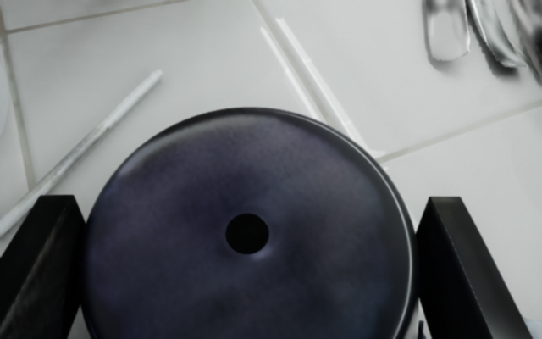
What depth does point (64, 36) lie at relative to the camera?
17.4 centimetres

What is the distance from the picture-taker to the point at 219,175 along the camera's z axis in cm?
9.1

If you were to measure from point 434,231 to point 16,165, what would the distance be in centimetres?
13.5

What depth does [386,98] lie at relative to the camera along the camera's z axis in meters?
0.176

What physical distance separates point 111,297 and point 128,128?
9.0 cm

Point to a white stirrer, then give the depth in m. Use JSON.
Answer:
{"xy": [41, 189], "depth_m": 0.134}

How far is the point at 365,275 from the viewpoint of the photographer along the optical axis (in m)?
0.078

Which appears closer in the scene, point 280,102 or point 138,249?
point 138,249

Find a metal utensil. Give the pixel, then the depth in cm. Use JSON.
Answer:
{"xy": [456, 37], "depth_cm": 18.9}

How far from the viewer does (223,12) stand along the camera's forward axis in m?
0.193

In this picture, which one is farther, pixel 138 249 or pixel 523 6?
pixel 523 6

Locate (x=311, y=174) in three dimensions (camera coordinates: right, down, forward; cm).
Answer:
(0.9, 0.1, 9.1)

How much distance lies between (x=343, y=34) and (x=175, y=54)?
0.079m

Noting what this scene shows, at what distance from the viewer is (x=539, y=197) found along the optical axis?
15.9 centimetres

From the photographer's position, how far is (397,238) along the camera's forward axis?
0.082 m

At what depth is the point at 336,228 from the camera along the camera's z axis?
0.084m

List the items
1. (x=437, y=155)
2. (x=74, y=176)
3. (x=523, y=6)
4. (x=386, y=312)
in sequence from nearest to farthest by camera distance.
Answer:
1. (x=386, y=312)
2. (x=74, y=176)
3. (x=437, y=155)
4. (x=523, y=6)

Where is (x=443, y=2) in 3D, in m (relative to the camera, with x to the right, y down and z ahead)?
(0.086, -0.084, 0.205)

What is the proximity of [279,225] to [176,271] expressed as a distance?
0.87 inches
